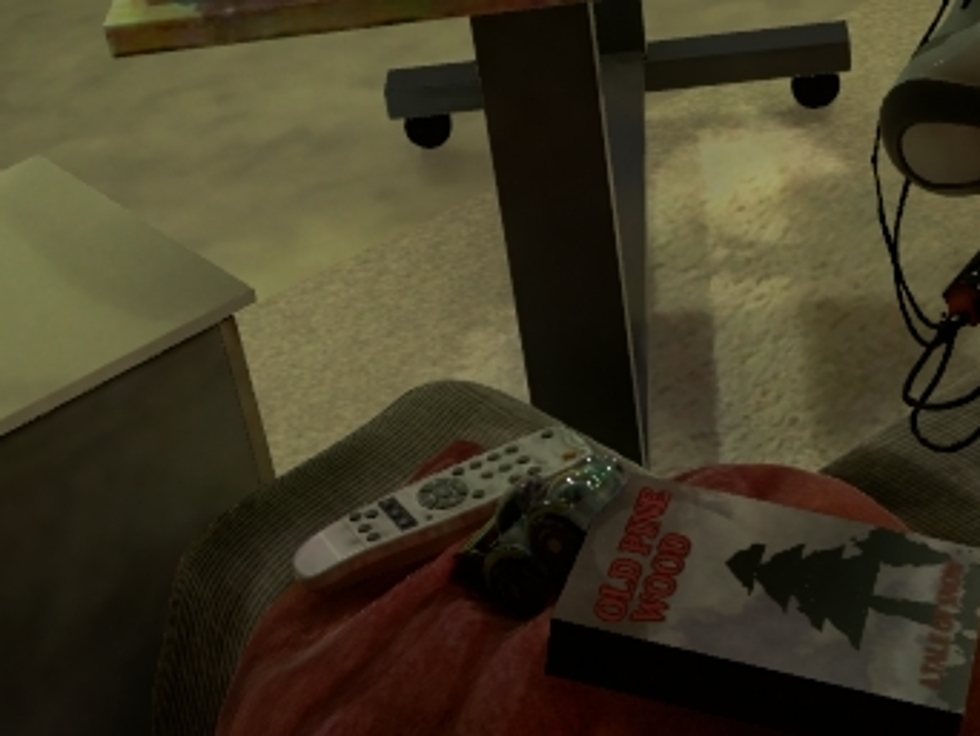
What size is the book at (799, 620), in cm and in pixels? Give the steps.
True span ≈ 17.1 cm
Endpoints: (573, 566), (973, 662)
Span in the image = √((973 − 573)² + (662 − 566)²) = 411 px
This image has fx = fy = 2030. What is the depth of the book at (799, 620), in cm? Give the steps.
Depth = focal length × true span ÷ span in the image = 2030 × 17.1 ÷ 411 = 84.5 cm
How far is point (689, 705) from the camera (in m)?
0.844
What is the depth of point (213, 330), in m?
1.145
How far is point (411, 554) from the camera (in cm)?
101.2
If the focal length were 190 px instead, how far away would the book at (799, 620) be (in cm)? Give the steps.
Depth = focal length × true span ÷ span in the image = 190 × 17.1 ÷ 411 = 7.9 cm
